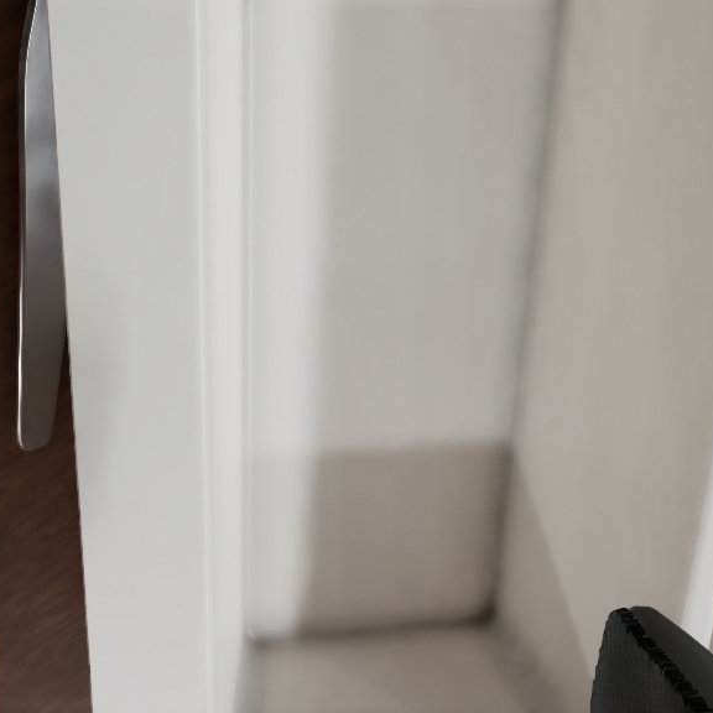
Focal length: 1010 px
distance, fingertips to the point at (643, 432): 8 cm
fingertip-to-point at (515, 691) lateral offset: Right: 4 cm
